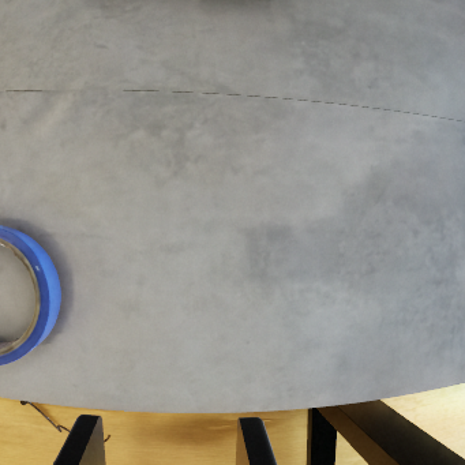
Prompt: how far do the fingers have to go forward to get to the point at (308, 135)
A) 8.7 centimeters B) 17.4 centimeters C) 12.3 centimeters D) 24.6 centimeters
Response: B) 17.4 centimeters

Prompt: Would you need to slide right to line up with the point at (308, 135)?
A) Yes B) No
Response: A) Yes

